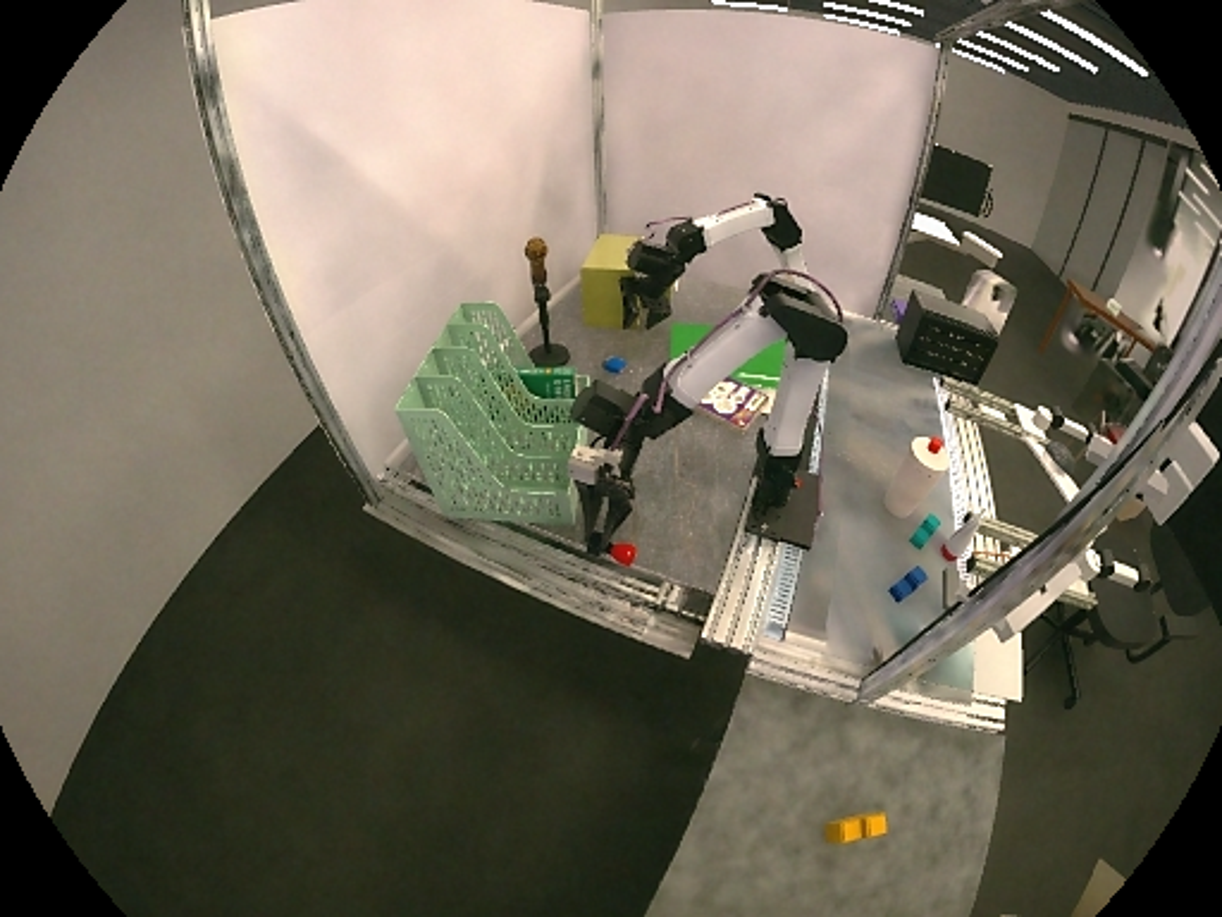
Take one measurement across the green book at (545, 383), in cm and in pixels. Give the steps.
Physical size: about 11.2 cm
Opposite edges: (523, 383), (576, 383)
Apparent size = 576 - 523 = 53 px
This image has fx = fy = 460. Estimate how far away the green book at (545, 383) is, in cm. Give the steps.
Distance = focal length * physical size / apparent size = 460 * 11.2 / 53 = 97.2 cm
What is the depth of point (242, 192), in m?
0.416
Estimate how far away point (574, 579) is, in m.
0.809
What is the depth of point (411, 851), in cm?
91.5
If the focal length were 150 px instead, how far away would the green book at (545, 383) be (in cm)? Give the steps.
Distance = focal length * physical size / apparent size = 150 * 11.2 / 53 = 31.7 cm
